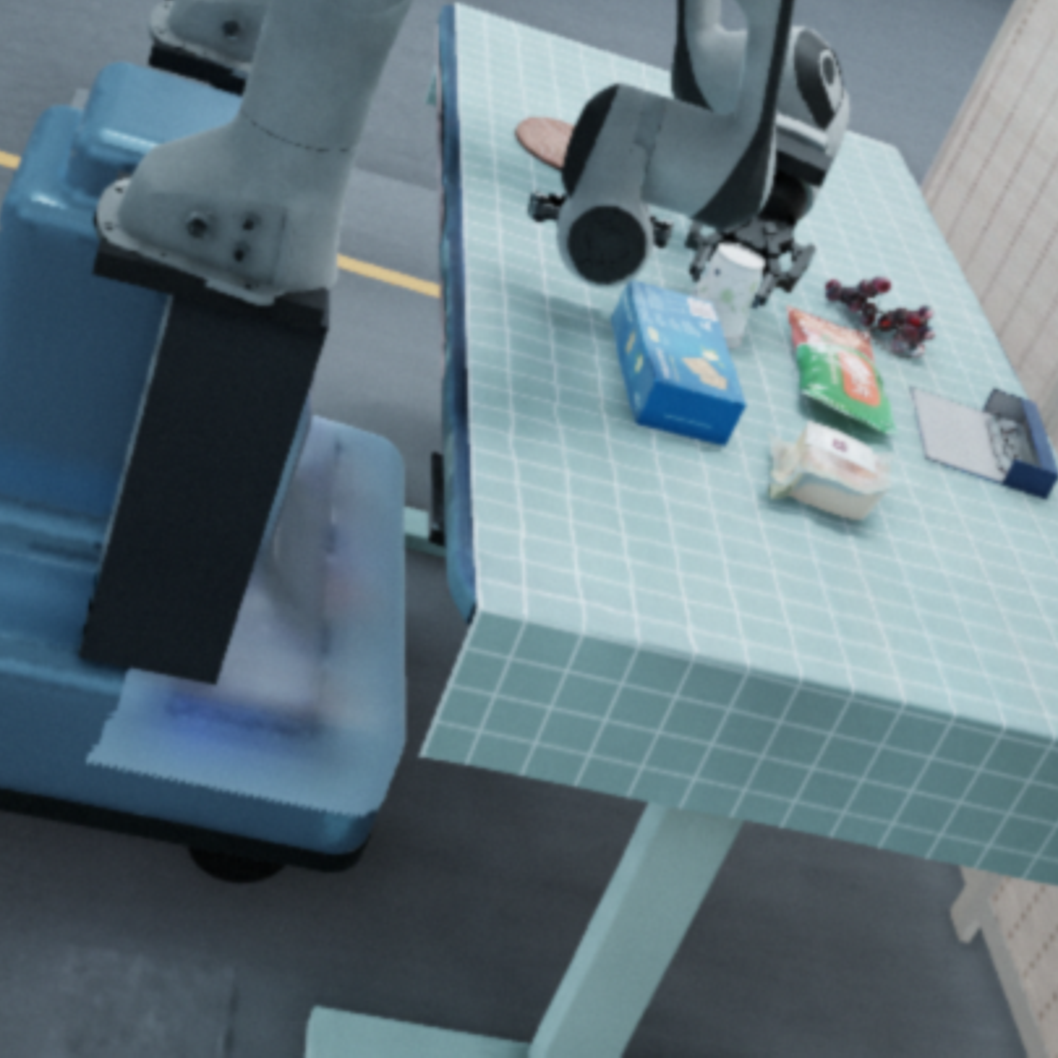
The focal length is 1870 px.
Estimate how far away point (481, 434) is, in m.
1.645
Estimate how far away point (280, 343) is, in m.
1.716
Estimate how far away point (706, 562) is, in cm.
160.1
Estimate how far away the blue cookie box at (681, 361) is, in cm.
192.1
